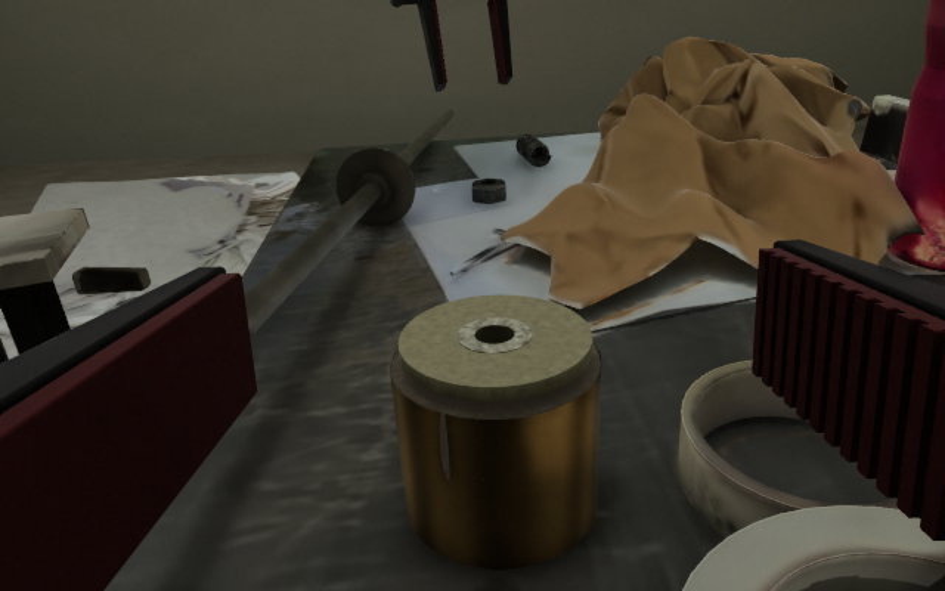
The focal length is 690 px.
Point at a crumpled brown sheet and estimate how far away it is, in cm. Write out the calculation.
Position in the image: (756, 188)
Edge pixels: (538, 212), (878, 161)
Apparent size = √((878 − 538)² + (212 − 161)²) = 344 px
Physical size ≈ 22.3 cm
Distance = focal length × physical size ÷ apparent size = 690 × 22.3 ÷ 344 = 44.7 cm
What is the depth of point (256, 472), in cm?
29.2
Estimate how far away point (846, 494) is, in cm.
26.2
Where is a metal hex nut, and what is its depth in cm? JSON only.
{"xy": [498, 189], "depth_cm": 60.8}
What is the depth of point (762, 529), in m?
0.208
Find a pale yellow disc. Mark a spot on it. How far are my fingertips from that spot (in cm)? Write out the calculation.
Where the fingertips would meet: at (498, 302), depth ≈ 12.7 cm
Pale yellow disc: at (485, 350), depth ≈ 22.8 cm
Ahead = object depth − fingertip depth = 22.8 − 12.7 = 10.1 cm
Right of the fingertips ≈ -0.1 cm
Down from the fingertips ≈ 1.7 cm
Straight-line distance = √(ahead² + right² + down²) = √(10.1² + (-0.1)² + 1.7²) = 10.2 cm
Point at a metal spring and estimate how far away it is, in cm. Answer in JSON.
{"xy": [532, 145], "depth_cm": 71.4}
